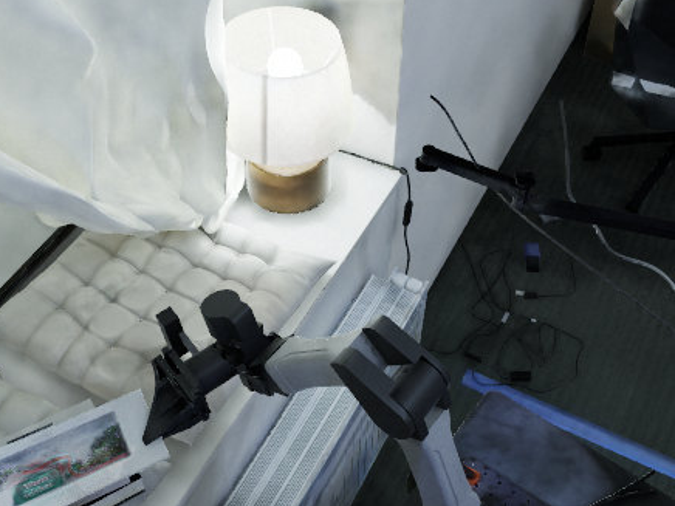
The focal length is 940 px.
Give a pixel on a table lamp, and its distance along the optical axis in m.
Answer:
[293,150], 1.620 m

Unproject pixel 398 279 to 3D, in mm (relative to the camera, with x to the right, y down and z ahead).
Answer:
(128, 55, 1961)

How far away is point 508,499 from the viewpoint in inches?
56.09

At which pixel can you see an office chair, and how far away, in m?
[641,198], 2.758 m

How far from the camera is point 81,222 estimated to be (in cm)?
132.9

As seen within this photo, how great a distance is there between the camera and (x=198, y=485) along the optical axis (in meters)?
1.53

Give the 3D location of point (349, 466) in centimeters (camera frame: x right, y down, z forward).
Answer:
(2.4, 43.5, 192.0)

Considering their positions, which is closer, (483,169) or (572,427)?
(483,169)

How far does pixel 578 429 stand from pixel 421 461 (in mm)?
1305

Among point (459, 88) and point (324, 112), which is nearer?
point (324, 112)

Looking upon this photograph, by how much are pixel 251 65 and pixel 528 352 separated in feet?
3.84

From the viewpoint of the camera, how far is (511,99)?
2735mm

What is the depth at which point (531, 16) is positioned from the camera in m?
2.57

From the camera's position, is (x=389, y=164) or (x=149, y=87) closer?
(x=149, y=87)

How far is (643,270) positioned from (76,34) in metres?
1.99

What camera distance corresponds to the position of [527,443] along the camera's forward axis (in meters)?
1.50

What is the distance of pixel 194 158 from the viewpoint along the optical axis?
159.0 cm

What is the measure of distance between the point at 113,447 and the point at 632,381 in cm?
159.1

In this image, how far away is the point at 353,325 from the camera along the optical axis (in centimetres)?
189.2
